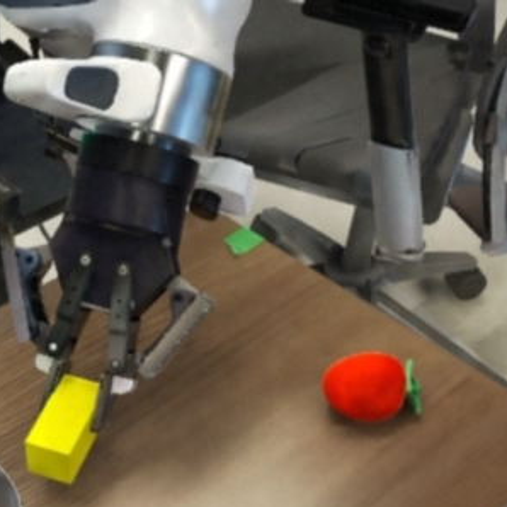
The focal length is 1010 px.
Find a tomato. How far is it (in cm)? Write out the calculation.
Pixel: (368, 393)
Endpoints: (364, 352), (378, 421)
Apparent span = sqrt((378 - 364)**2 + (421 - 352)**2) = 70 px
True span ~ 4.8 cm
Depth = focal length * true span / apparent span = 1010 * 4.8 / 70 = 69.3 cm
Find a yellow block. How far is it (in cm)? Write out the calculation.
Pixel: (65, 426)
Endpoints: (42, 474), (89, 381)
Apparent span = sqrt((89 - 42)**2 + (474 - 381)**2) = 104 px
True span ~ 6.6 cm
Depth = focal length * true span / apparent span = 1010 * 6.6 / 104 = 64.1 cm
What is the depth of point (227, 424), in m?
0.690
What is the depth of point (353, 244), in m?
1.609
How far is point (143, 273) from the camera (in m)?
0.615
